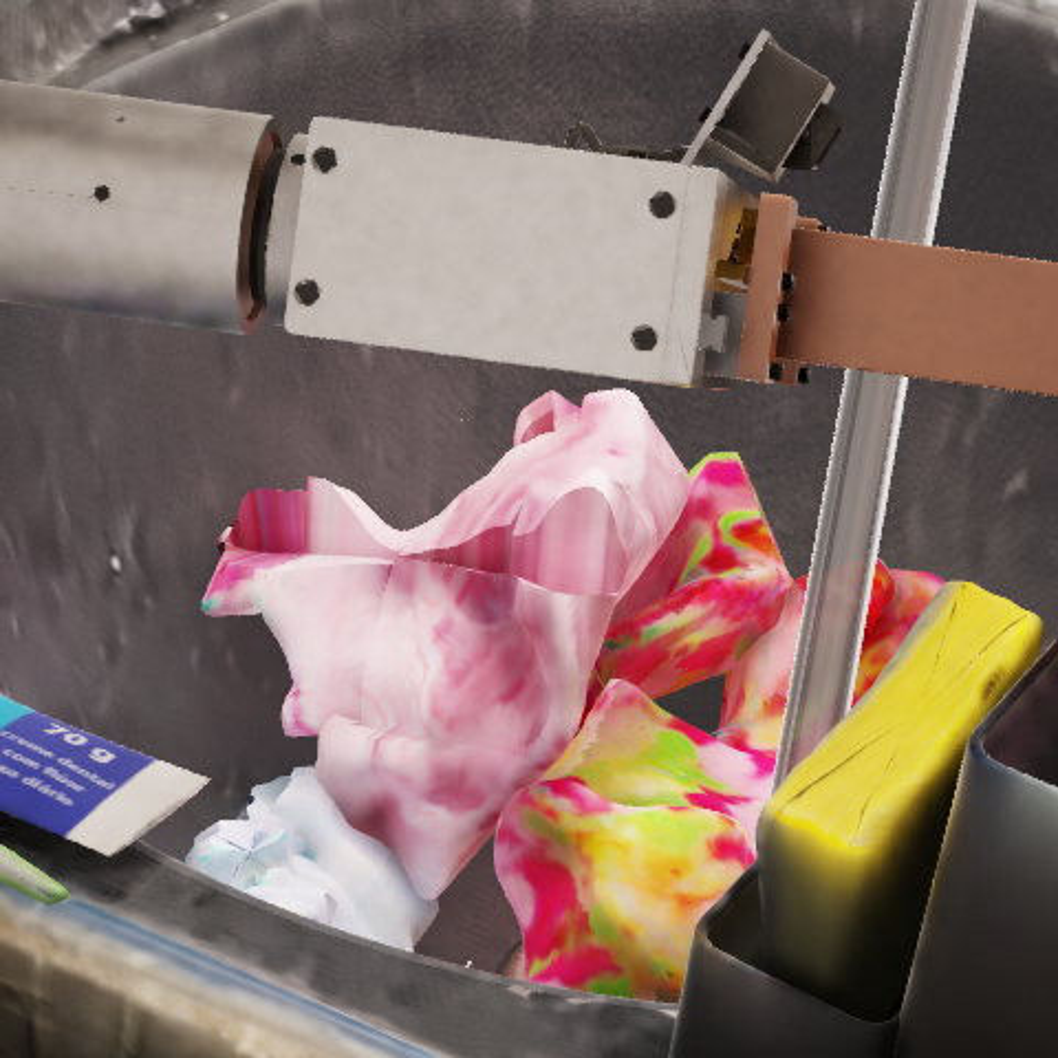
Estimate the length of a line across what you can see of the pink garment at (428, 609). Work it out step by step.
Actual size ≈ 13.5 cm
Edge pixels: (302, 736), (639, 399)
Size in pixels = sqrt((639 - 302)^2 + (736 - 399)^2) = 477 px
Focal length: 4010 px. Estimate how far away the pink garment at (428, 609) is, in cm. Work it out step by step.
Depth = focal length * actual size / size in pixels = 4010 * 13.5 / 477 = 113.5 cm
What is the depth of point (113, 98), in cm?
86.9
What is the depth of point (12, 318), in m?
1.104
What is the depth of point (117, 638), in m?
1.143
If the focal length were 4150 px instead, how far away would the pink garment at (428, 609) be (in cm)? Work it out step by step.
Depth = focal length * actual size / size in pixels = 4150 * 13.5 / 477 = 117.5 cm
